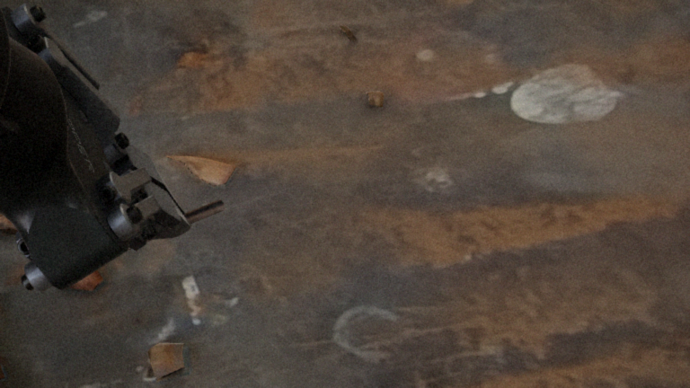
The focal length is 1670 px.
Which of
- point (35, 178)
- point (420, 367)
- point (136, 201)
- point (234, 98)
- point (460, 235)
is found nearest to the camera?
point (35, 178)

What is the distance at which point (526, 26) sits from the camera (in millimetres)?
772

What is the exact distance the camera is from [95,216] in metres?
0.49

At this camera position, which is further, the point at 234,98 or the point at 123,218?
the point at 234,98

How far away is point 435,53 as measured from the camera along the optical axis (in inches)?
29.90

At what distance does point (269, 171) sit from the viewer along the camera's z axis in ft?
2.32

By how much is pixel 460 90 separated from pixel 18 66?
0.31 meters

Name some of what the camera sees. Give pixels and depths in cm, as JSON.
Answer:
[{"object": "pointed wood chip", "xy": [216, 177], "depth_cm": 70.2}, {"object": "thin brown rod", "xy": [211, 211], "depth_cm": 62.5}]

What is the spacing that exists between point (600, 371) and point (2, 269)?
0.24 m

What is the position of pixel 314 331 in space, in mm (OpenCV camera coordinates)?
(-12, 53, 642)

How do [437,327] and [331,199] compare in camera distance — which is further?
[331,199]

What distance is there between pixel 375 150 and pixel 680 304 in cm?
14.8

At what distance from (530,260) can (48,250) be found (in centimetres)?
23.4

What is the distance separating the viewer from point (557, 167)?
70.4 cm

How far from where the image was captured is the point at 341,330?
0.64 metres

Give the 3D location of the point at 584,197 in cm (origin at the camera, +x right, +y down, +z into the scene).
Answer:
(9.9, 0.1, 69.1)

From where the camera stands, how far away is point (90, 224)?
0.49 meters

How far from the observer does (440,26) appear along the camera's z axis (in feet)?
2.54
